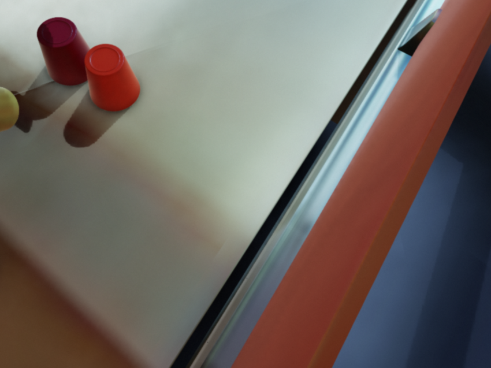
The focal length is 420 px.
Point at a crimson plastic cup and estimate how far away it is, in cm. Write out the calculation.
Location: (60, 41)
Endpoints: (56, 17), (76, 84)
Apparent size = sqrt((76 - 56)^2 + (84 - 17)^2) = 70 px
Actual size: about 10.1 cm
Depth = focal length * actual size / apparent size = 420 * 10.1 / 70 = 60.6 cm
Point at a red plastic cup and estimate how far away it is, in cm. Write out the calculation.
Location: (111, 63)
Endpoints: (92, 47), (125, 109)
Apparent size = sqrt((125 - 92)^2 + (109 - 47)^2) = 70 px
Actual size: about 10.1 cm
Depth = focal length * actual size / apparent size = 420 * 10.1 / 70 = 60.6 cm
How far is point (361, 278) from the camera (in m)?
0.203
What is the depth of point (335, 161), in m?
0.591
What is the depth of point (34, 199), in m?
0.576
